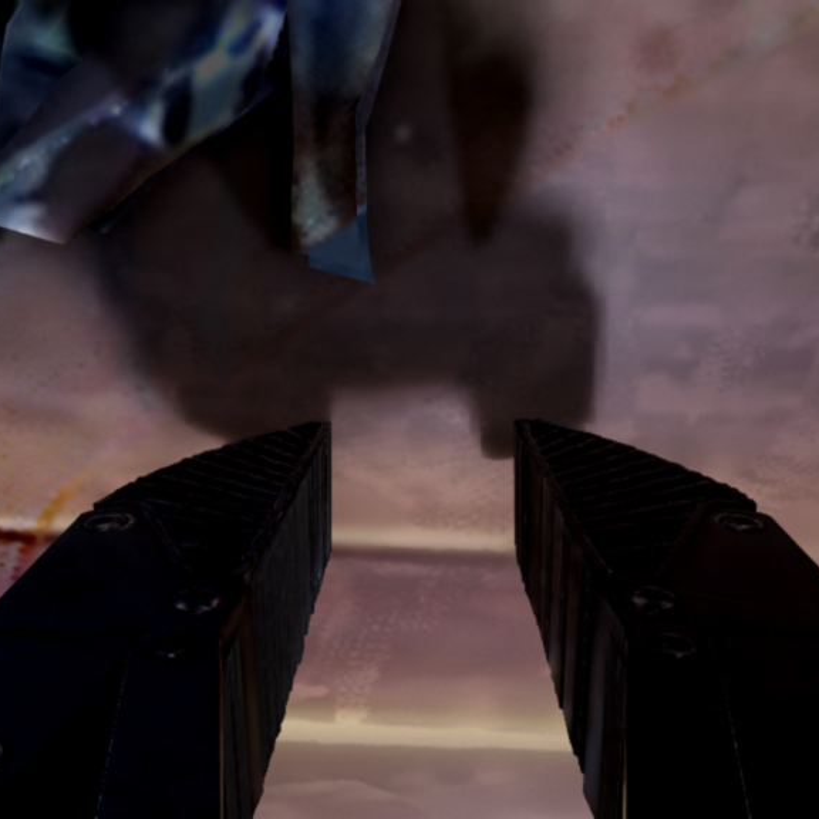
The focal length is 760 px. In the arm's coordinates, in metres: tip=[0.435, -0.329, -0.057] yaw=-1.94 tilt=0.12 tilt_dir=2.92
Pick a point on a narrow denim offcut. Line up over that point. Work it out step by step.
Narrow denim offcut: pixel (329, 161)
Going straight down, the gripper lands at: (419, 424)
Error right in the image ≈ -0.018 m
Error up in the image ≈ 0.056 m
Image right, in the arm's axes = (cos(yaw), sin(yaw)) = (cos(-1.94), sin(-1.94)) = (-0.361, -0.933)
Image up, in the arm's axes = (-sin(yaw), cos(yaw)) = (0.933, -0.361)
Move = error right × image right + error up × image up = -0.018 × (-0.361, -0.933) + 0.056 × (0.933, -0.361) = (0.059, -0.003) m
Goal = tip + move = (0.435, -0.329) + (0.059, -0.003) = (0.494, -0.332) m
Length of the move = √(0.059² + (-0.003)²) = 0.059 m
Already lined up (within 0.02 m)? 0.059 ≥ 0.02, so no
